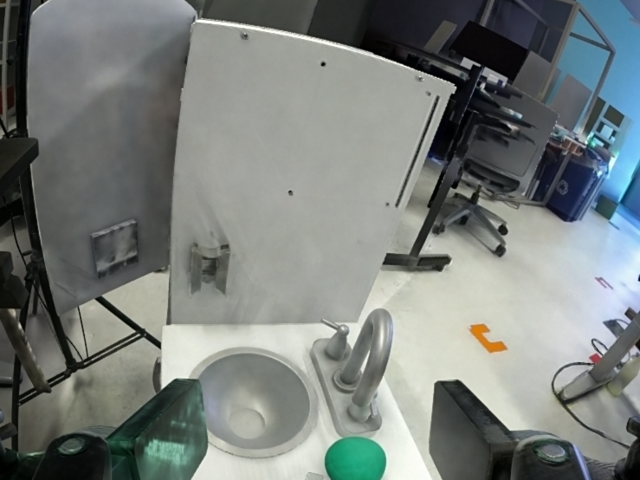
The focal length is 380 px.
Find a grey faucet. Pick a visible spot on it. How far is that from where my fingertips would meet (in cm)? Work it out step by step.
Where the fingertips would meet: pixel (315, 410), depth ≈ 9.8 cm
Grey faucet: pixel (379, 327), depth ≈ 35.7 cm
Ahead = object depth − fingertip depth = 35.7 − 9.8 = 25.9 cm
Right of the fingertips ≈ 4.9 cm
Down from the fingertips ≈ 0.5 cm
Distance = √(ahead² + right² + down²) = √(25.9² + 4.9² + 0.5²) = 26.4 cm
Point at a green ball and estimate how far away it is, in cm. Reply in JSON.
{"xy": [357, 471], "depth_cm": 34.6}
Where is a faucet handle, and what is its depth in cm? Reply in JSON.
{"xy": [339, 342], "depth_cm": 49.5}
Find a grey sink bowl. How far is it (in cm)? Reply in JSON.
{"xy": [255, 415], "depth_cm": 49.2}
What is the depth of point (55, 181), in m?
0.417
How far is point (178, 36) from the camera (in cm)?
44.1
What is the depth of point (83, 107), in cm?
39.1
